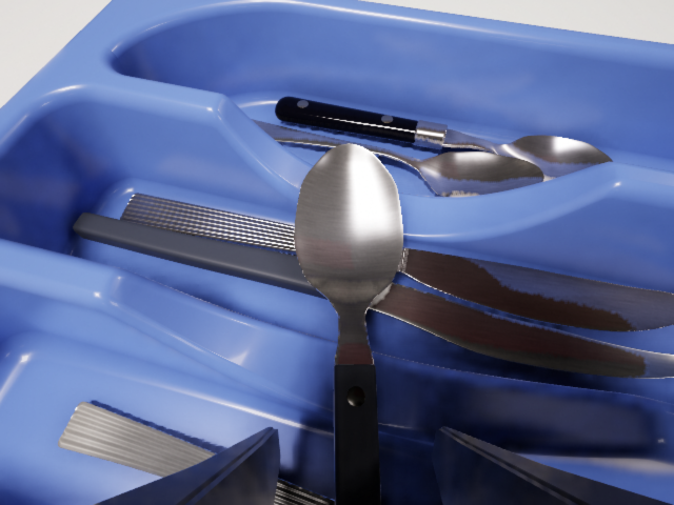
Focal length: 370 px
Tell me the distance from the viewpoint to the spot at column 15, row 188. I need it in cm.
11.8 cm.
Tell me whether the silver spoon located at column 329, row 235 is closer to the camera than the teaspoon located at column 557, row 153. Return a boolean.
True
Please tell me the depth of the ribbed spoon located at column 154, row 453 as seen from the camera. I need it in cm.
10.6 cm.
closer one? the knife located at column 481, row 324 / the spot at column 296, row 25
The knife located at column 481, row 324.
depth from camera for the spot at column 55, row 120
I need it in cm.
12.5 cm.
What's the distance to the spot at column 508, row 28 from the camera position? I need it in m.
0.139 m.
